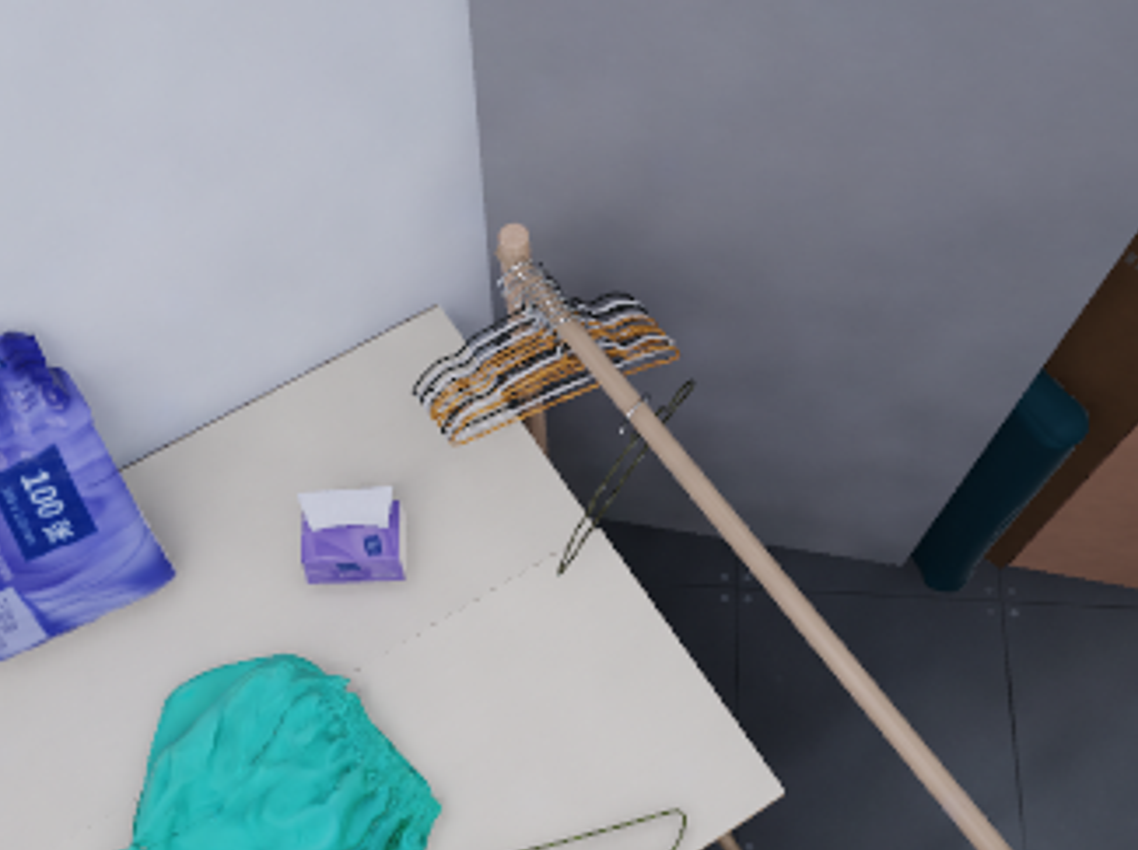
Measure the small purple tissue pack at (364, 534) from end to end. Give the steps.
Physical size ≈ 12.5 cm
Edge pixels: (301, 538), (405, 533)
Size in pixels = sqrt((405 - 301)^2 + (538 - 533)^2) = 104 px
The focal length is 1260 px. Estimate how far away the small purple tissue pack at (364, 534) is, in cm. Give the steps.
Depth = focal length * physical size / size in pixels = 1260 * 12.5 / 104 = 151.4 cm
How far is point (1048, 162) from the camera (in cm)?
137.1
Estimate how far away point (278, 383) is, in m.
1.675
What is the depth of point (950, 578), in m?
2.331
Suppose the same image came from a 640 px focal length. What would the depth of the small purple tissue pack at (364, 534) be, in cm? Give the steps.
Depth = focal length * physical size / size in pixels = 640 * 12.5 / 104 = 76.9 cm
